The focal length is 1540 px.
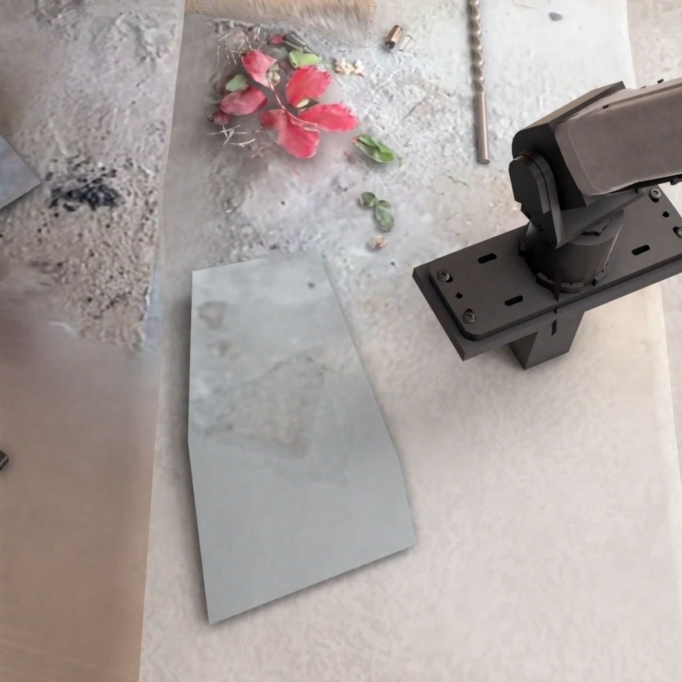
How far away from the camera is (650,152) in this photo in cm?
94.9

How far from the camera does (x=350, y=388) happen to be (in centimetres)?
120.6

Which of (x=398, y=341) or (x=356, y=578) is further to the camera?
(x=398, y=341)

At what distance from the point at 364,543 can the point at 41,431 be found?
0.842ft

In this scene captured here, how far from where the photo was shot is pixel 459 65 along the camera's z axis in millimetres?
1398

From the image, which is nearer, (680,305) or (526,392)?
(526,392)

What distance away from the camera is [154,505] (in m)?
1.16

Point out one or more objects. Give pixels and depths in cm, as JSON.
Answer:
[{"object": "grey sheet", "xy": [262, 513], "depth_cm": 115.0}, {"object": "green leaf", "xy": [385, 216], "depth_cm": 130.4}, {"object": "red flower", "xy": [240, 100], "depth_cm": 132.5}]

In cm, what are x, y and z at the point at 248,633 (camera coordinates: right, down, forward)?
(-6.7, 21.2, 111.5)

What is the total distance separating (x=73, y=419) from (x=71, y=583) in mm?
120

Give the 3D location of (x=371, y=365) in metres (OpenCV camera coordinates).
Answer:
(0.024, 0.019, 1.236)

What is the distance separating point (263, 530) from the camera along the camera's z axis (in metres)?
1.14

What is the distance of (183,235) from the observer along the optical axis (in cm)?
128.7

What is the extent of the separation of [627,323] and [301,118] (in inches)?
12.87

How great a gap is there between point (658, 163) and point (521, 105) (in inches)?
17.44

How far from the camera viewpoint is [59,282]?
1114mm

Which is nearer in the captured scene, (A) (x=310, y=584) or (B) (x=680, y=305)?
(A) (x=310, y=584)

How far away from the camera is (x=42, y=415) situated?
106.0cm
